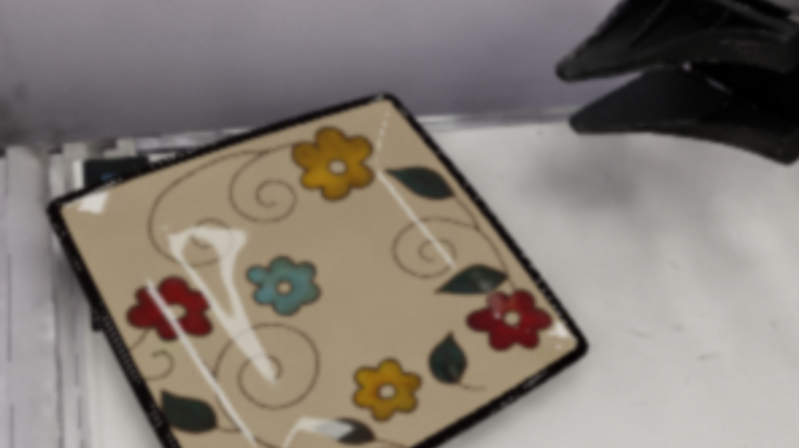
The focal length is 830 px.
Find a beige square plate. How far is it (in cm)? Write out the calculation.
Position in the image: (287, 354)
Endpoints: (131, 388), (480, 194)
Size in pixels = sqrt((480 - 131)^2 + (388 - 194)^2) = 399 px
True size ≈ 21.7 cm
Distance = focal length * true size / size in pixels = 830 * 21.7 / 399 = 45.1 cm
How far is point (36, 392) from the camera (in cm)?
41.2
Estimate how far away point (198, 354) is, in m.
0.408
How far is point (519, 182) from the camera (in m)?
0.536
